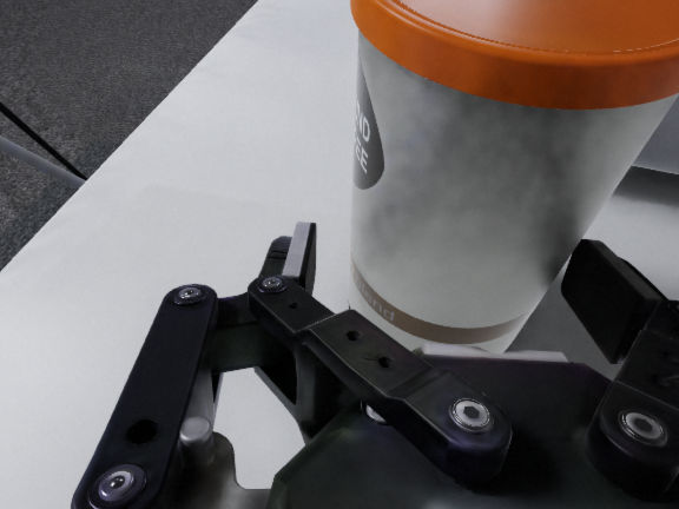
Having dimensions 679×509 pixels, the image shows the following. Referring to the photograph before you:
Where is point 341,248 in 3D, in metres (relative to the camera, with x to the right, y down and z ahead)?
(0.001, -0.003, 0.216)

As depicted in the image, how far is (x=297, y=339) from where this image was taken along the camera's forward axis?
0.09m

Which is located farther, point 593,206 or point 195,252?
point 195,252

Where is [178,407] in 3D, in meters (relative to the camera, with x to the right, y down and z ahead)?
(-0.027, 0.026, 0.076)

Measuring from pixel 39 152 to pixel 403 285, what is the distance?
1880 millimetres

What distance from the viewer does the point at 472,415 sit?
0.07 meters

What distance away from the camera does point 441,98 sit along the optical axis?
85mm

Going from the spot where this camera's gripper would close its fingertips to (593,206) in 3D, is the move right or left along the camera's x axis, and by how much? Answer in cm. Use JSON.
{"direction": "right", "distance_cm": 2.5}

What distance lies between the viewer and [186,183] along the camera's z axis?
243 mm

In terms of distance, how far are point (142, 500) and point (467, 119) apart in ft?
0.27

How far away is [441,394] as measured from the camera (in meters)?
0.07

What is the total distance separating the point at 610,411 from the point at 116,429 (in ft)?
0.25

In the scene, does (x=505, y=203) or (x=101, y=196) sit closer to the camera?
(x=505, y=203)

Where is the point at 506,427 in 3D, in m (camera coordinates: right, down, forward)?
(0.024, 0.025, 0.065)

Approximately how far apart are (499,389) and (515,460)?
0.050 feet

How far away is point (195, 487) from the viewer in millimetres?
71

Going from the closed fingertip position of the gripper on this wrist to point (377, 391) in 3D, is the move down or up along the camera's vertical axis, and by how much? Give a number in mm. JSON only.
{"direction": "down", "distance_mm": 27}

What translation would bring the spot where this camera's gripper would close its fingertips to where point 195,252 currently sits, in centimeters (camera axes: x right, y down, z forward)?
(-10.3, 0.4, 4.8)

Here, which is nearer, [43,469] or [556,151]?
[556,151]

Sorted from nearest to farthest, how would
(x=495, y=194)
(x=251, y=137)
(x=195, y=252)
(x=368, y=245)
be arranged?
1. (x=495, y=194)
2. (x=368, y=245)
3. (x=195, y=252)
4. (x=251, y=137)

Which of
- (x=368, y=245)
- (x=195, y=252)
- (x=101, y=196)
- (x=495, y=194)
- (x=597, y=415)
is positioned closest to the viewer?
(x=597, y=415)

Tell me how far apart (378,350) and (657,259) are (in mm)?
194

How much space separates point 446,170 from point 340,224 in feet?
0.43

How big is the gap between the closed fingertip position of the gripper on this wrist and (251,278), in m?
0.09

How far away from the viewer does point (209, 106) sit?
0.28m

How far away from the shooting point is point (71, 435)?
16.3 cm

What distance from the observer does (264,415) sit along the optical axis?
168mm
